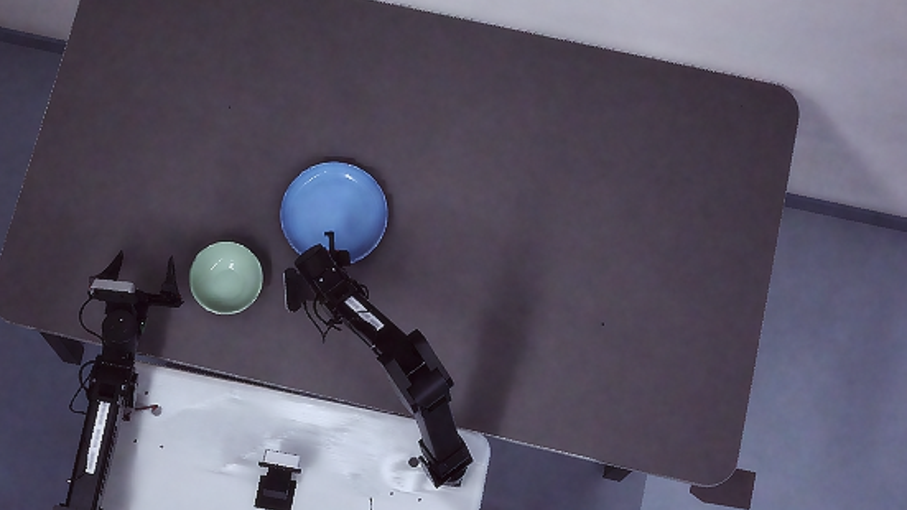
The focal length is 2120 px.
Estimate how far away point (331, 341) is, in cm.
388.2
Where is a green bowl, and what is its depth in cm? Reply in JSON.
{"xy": [229, 277], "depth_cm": 389.9}
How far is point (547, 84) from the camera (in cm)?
399.0
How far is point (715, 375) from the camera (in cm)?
387.8
